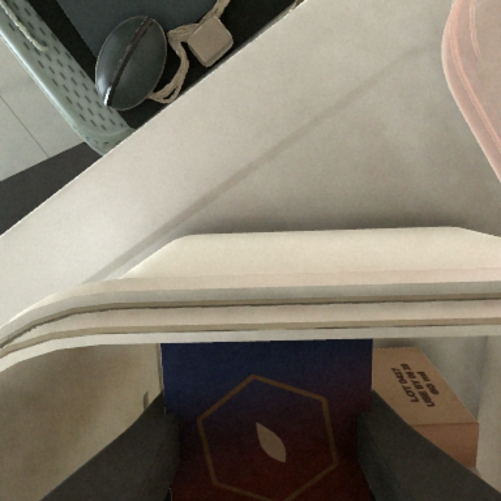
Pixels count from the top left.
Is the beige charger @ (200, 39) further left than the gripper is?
Yes

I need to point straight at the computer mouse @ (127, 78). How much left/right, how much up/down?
Move 0.132 m to the left and 0.027 m up to align with the computer mouse @ (127, 78).

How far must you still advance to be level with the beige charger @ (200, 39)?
Roughly 0.400 m ahead of the tips.

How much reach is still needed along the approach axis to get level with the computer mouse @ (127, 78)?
0.378 m or so.

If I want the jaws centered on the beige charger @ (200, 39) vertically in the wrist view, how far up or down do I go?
Jog 0.061 m up.

